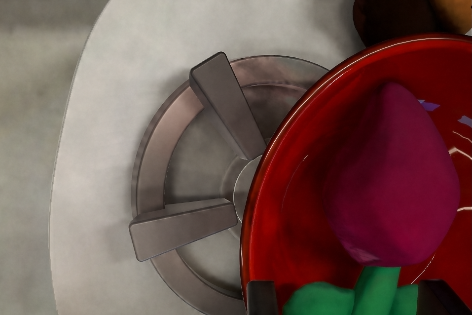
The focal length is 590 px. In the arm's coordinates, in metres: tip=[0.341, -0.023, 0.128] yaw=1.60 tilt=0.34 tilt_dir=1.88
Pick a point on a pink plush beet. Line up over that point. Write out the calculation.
Pink plush beet: at (379, 225)
Spot straight below the gripper: (255, 249)
Offset right in the image: about 0.045 m
Offset up in the image: about 0.011 m
Image right, in the arm's axes = (cos(yaw), sin(yaw)) = (cos(1.60), sin(1.60)) = (-0.029, 1.000)
Image up, in the arm's axes = (-sin(yaw), cos(yaw)) = (-1.000, -0.029)
Move = offset right * image right + offset up * image up = 0.045 * (-0.029, 1.000) + 0.011 * (-1.000, -0.029) = (-0.012, 0.045) m
Goal = tip + move = (0.341, -0.023) + (-0.012, 0.045) = (0.329, 0.022) m
Distance to move = sqrt((-0.012)^2 + 0.045^2) = 0.047 m
Lined up already (within 0.02 m)? 0.047 >= 0.02, so no
